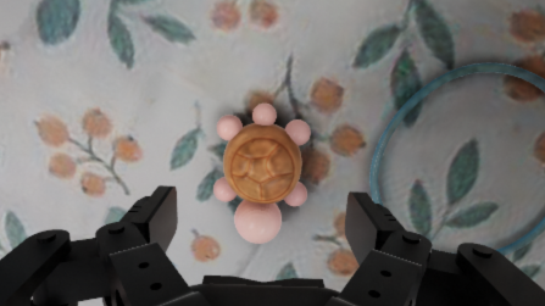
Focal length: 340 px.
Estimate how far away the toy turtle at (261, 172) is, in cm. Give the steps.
Physical span ≈ 8.5 cm
Edges: (257, 243), (265, 103)
Span in pixels = √((265 − 257)² + (243 − 103)²) = 140 px
Distance = focal length × physical span / span in pixels = 340 × 8.5 / 140 = 20.6 cm
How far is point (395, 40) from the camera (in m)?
0.204
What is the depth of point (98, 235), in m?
0.102
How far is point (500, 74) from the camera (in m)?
0.207
